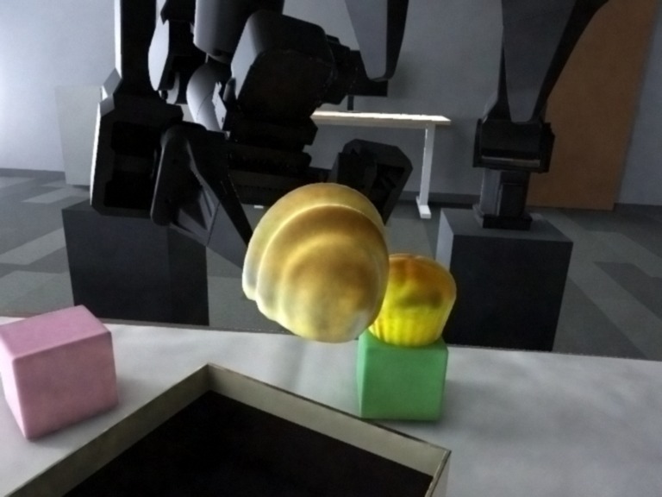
How far back from the croissant located at <322, 284> is the pink cube located at <60, 387> along the optical axis?
[a] 26.9cm [b] 8.8cm [c] 15.4cm

c

which is deeper the green cube located at <406, 381> or point <293, 342>
[a] point <293, 342> [b] the green cube located at <406, 381>

a

In the actual world, point <293, 342> is how far from the pink cube located at <60, 387>?
[a] 9.9cm [b] 82.8cm [c] 20.1cm [d] 40.8cm

c

For this image, is point <140, 333> less than 100cm away from the camera?
[a] Yes [b] No

a

